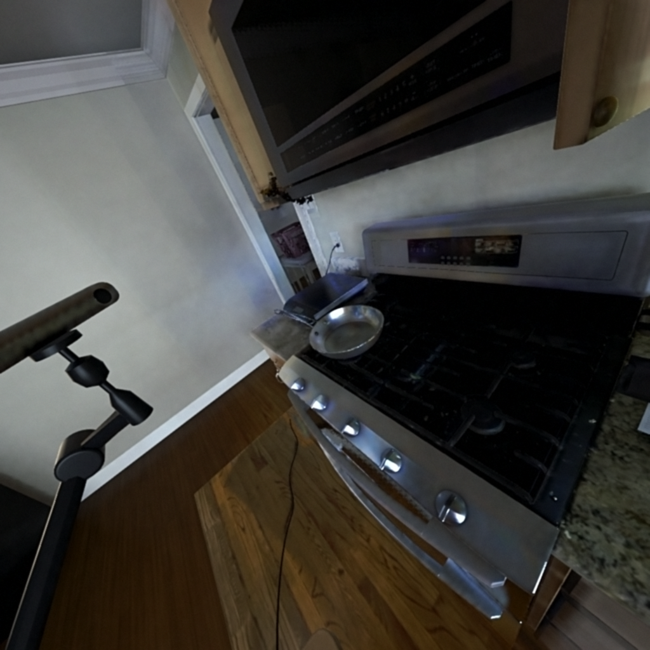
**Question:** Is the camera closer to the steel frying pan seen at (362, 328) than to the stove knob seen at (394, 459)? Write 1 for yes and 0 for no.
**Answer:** 0

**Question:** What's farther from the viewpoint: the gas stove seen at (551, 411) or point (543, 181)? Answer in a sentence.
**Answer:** Of the gas stove seen at (551, 411) and point (543, 181), the more remote from the camera is point (543, 181).

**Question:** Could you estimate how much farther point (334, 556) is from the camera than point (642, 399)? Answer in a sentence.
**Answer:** The difference in camera distance, point (334, 556) minus point (642, 399), is 87.7 centimeters.

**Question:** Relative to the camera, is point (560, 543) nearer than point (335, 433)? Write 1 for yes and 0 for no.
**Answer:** 1

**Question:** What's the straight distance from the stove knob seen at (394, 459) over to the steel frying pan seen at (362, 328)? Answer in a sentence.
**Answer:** The stove knob seen at (394, 459) and the steel frying pan seen at (362, 328) are 46.7 centimeters apart.

